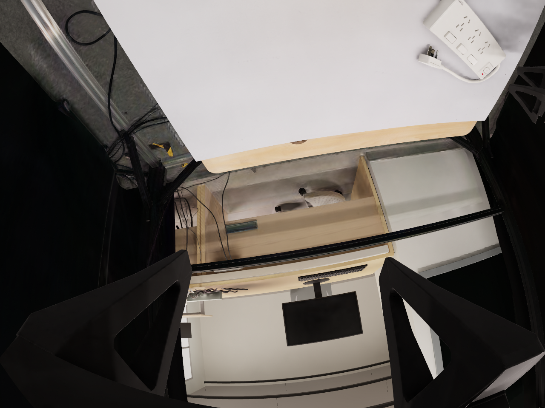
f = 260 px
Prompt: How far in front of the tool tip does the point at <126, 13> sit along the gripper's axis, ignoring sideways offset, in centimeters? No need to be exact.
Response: 26 centimetres

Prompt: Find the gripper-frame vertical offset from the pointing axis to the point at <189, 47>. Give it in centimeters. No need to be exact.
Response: 13 centimetres up

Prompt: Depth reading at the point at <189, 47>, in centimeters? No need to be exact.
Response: 34 centimetres

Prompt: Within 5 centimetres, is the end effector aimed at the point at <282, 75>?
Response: no

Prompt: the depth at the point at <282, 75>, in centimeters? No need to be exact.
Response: 42 centimetres

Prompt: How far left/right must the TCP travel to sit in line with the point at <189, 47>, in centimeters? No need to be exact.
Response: 16 centimetres to the left

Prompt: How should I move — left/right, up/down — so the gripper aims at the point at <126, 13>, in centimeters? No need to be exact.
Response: 23 centimetres to the left and 19 centimetres up

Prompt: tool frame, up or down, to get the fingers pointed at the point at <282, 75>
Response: up

